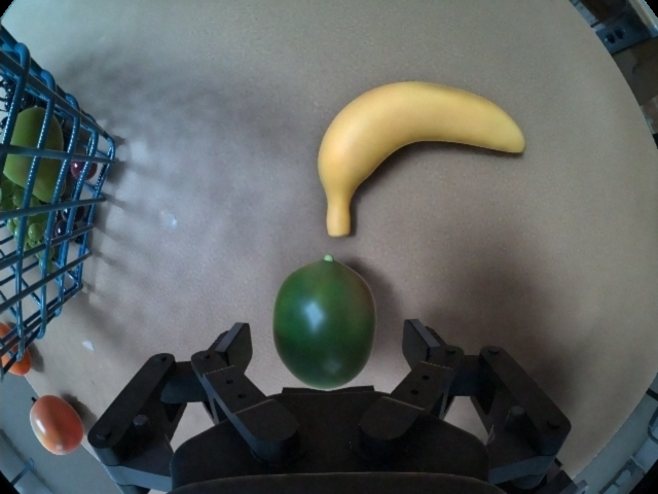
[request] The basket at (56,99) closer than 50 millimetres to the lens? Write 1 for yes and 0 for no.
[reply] 0
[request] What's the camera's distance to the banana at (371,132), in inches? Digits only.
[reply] 5.5
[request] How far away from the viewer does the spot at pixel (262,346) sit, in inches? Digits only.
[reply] 7.4
